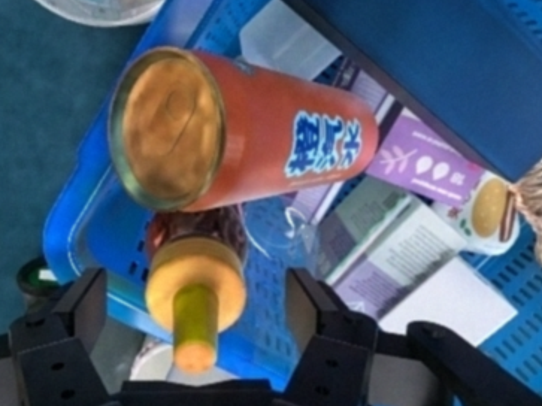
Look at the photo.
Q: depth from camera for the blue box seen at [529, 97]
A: Approximately 19.5 cm.
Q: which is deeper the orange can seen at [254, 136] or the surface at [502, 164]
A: The surface at [502, 164].
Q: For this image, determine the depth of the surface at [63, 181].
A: Approximately 26.0 cm.
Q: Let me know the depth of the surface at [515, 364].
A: Approximately 31.9 cm.
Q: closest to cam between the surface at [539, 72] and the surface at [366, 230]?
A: The surface at [539, 72].
